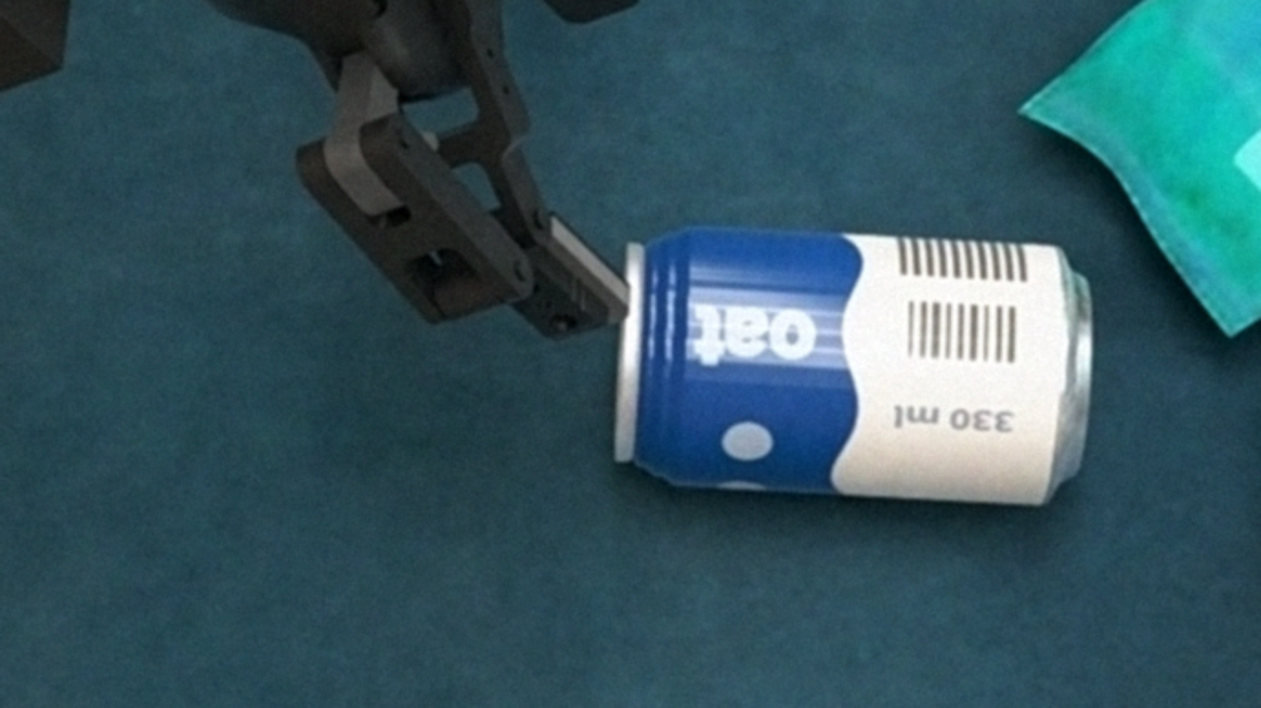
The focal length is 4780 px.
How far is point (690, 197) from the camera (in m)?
1.268
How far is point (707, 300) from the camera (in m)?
1.170
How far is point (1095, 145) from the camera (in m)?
1.262
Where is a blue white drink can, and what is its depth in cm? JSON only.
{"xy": [1002, 398], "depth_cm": 117.0}
